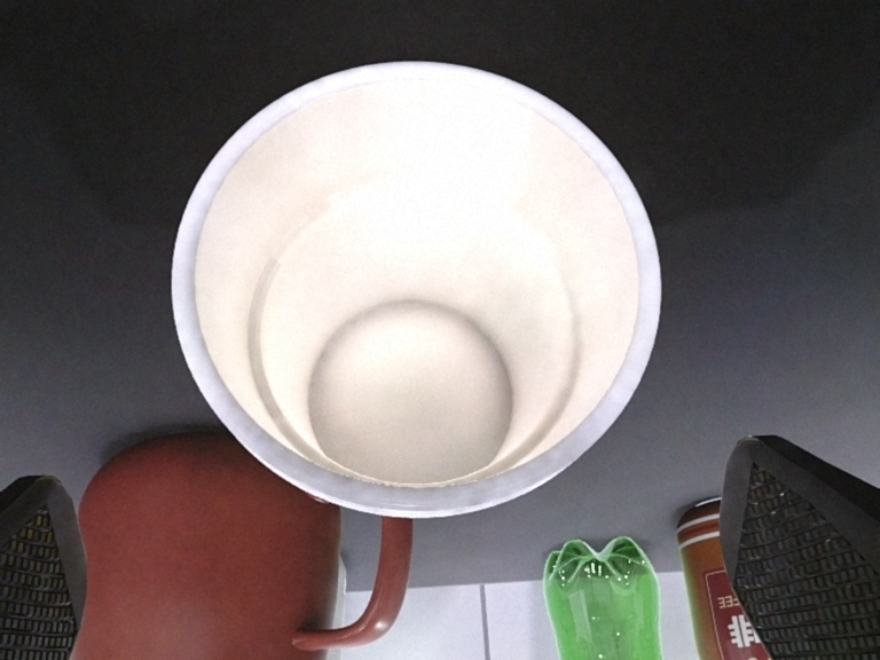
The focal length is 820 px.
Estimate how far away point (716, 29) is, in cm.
13.6
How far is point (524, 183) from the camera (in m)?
0.15
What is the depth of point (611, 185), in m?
0.13
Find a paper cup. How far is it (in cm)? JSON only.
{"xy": [438, 306], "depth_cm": 20.6}
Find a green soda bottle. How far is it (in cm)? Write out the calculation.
Location: (604, 620)
Endpoints: (545, 602), (659, 597)
Size in the image = sqrt((659 - 545)^2 + (602 - 597)^2) = 114 px
True size ≈ 6.1 cm
Depth = focal length * true size / size in the image = 820 * 6.1 / 114 = 43.9 cm
